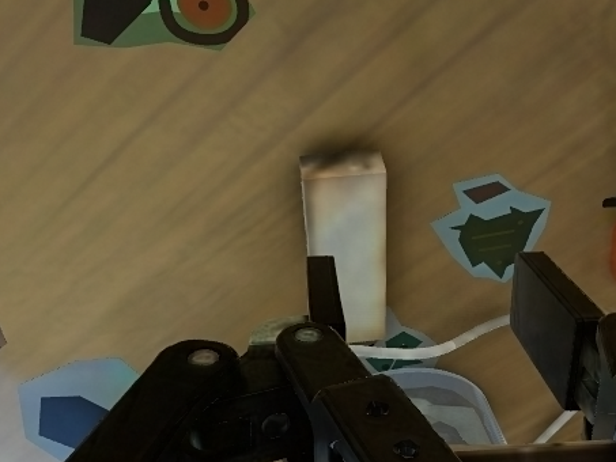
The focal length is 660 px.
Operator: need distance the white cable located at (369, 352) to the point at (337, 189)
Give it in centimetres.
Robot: Looks like 5.7 cm.
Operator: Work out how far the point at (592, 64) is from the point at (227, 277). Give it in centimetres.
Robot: About 14.2 cm apart.
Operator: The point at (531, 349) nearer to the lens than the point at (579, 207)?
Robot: Yes
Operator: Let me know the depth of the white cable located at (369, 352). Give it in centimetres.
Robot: Maybe 22.0 cm.
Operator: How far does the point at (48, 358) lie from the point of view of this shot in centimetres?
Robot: 26.2 cm or so.
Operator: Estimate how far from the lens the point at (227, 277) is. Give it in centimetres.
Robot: It's 24.3 cm away.
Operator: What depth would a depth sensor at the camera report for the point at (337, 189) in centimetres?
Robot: That's 20.4 cm.
